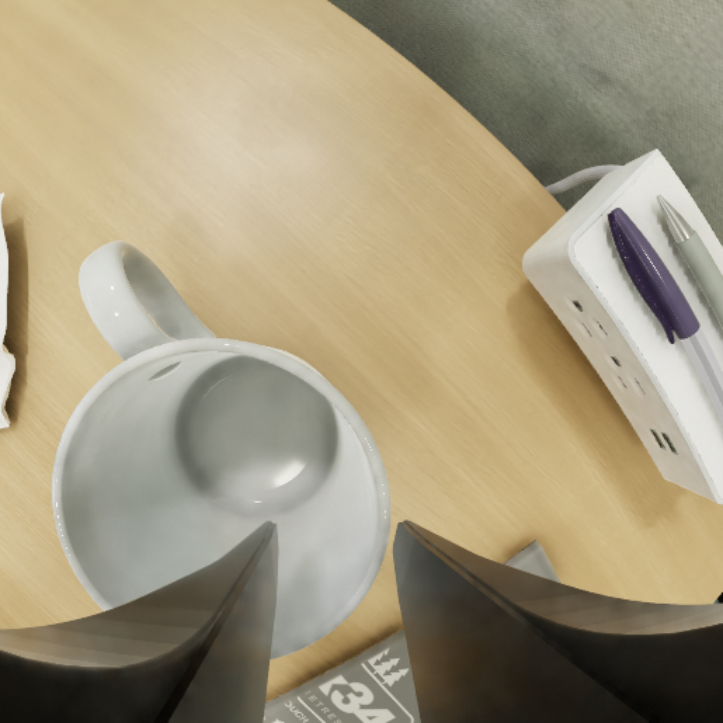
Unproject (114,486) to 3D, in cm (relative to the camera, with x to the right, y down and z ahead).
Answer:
(-8.1, 4.1, 14.9)

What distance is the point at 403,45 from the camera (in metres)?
0.368

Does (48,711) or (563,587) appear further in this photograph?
(563,587)

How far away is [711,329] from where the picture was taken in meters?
0.176

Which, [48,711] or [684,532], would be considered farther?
[684,532]

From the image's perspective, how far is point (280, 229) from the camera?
23.6 cm

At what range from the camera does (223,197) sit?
0.761 feet

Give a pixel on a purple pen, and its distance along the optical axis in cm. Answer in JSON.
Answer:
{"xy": [682, 317], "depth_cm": 16.2}

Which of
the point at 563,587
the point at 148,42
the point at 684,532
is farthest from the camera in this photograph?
the point at 684,532

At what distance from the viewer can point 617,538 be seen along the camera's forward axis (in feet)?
0.865

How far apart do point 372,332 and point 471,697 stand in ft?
0.635

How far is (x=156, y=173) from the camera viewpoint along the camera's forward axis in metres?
0.228

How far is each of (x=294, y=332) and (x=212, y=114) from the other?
12.0cm

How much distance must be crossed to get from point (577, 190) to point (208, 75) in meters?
0.284

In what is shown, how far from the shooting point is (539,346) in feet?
0.827

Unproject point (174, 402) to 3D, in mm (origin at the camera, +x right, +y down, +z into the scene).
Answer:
(-81, 17, 210)

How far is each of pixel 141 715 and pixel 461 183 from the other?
255 mm

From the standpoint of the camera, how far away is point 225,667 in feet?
0.154
